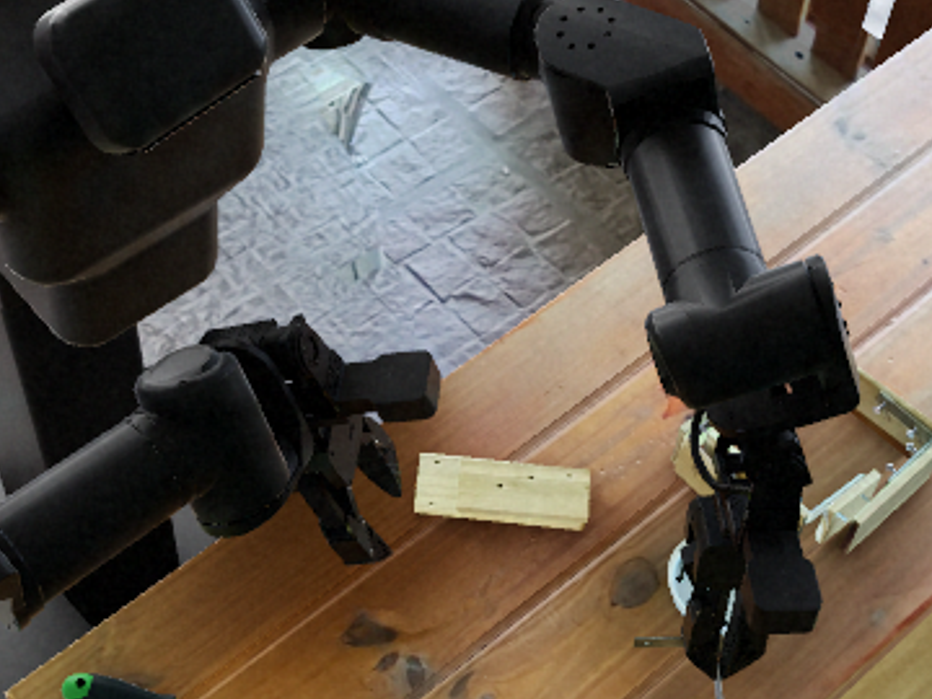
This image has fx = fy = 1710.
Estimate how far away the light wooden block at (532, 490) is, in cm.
155.2
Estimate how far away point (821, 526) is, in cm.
153.8
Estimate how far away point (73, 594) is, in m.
2.285
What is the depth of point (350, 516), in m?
1.396
